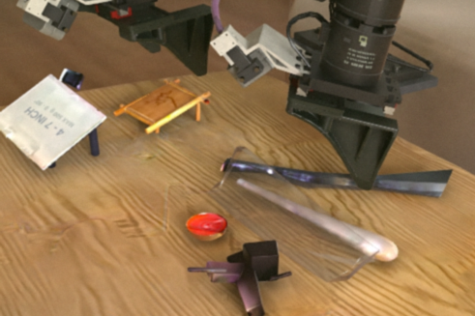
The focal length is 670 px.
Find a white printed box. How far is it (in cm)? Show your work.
Pixel: (28, 124)
Edges: (23, 153), (88, 103)
Apparent size = √((88 − 23)² + (153 − 103)²) = 82 px
Actual size ≈ 7.9 cm
Depth = focal length × actual size / apparent size = 670 × 7.9 / 82 = 64.5 cm
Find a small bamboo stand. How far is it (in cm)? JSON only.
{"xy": [152, 112], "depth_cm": 75.0}
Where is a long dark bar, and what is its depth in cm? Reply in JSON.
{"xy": [389, 183], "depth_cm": 66.1}
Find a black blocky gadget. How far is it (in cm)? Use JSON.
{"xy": [261, 257], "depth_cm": 51.5}
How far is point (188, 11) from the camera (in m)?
0.675
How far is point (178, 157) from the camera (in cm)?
69.5
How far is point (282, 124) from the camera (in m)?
0.777
